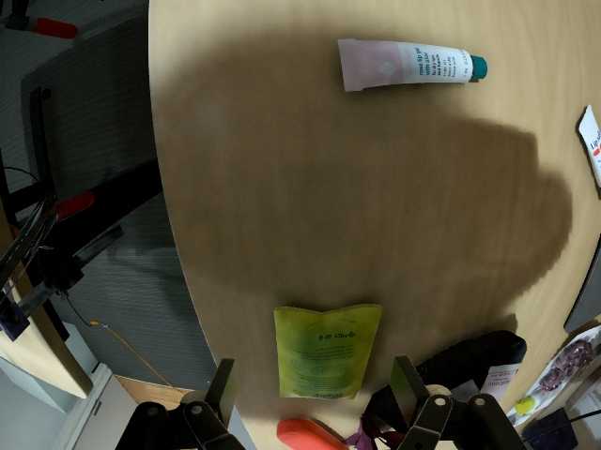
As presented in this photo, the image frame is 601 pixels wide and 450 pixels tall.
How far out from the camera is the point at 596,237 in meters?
0.136

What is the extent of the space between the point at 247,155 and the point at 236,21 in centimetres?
6.5

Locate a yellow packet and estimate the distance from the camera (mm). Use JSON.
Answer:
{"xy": [321, 339], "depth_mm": 142}

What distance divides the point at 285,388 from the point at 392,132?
180mm

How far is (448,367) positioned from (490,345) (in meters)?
0.035

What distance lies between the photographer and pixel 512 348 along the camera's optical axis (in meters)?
0.132

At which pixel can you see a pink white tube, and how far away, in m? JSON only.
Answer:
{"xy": [356, 56], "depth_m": 0.096}

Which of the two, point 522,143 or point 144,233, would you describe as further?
point 144,233

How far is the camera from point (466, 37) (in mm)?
92

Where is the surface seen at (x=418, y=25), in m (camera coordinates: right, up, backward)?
(0.055, 0.093, -0.092)

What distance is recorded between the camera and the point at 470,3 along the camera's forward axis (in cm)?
8.3

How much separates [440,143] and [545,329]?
0.240 m

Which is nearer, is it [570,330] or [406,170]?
[406,170]

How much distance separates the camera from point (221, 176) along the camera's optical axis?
0.399 feet

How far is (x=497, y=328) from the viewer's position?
0.167 meters

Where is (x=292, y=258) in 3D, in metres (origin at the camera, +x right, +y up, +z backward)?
(-0.004, -0.017, -0.138)

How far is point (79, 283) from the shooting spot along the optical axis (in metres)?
1.094

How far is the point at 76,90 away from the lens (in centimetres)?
72.5

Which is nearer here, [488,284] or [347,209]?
[347,209]
